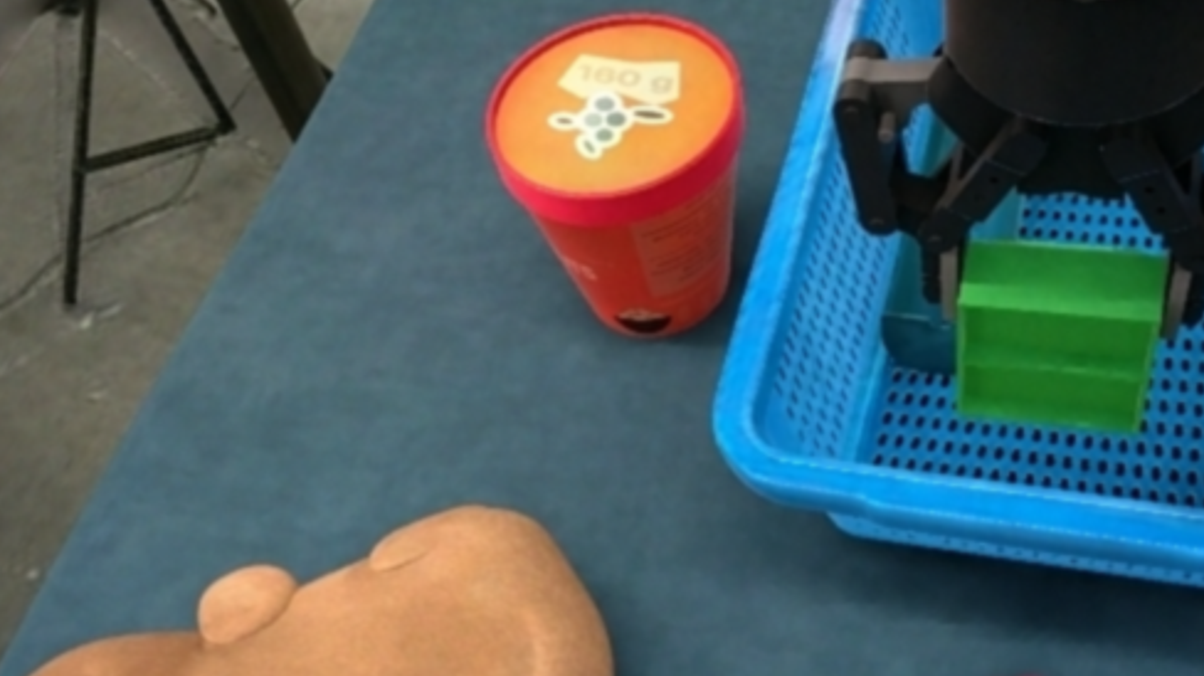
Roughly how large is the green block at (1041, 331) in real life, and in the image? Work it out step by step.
True size: about 6.2 cm
Edge pixels: (957, 323), (1156, 344)
Size in the image = sqrt((1156 - 957)^2 + (344 - 323)^2) = 200 px
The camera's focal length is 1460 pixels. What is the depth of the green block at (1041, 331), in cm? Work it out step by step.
Distance = focal length * true size / size in the image = 1460 * 6.2 / 200 = 45.3 cm
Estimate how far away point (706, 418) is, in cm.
70.0
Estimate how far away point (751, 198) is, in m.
0.772
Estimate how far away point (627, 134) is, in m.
0.642
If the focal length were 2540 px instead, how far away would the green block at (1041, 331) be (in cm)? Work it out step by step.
Distance = focal length * true size / size in the image = 2540 * 6.2 / 200 = 78.7 cm
